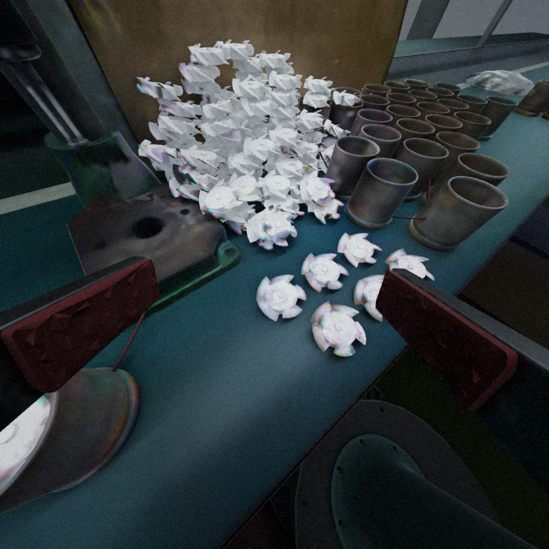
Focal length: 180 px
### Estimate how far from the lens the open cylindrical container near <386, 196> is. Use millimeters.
205 mm

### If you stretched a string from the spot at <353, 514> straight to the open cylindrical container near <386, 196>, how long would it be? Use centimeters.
63.2 cm

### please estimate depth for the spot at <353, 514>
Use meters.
0.391 m

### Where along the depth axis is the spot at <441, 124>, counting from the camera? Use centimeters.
32.1 cm

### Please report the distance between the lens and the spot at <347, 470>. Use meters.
0.444 m

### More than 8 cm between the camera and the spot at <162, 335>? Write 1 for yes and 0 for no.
1

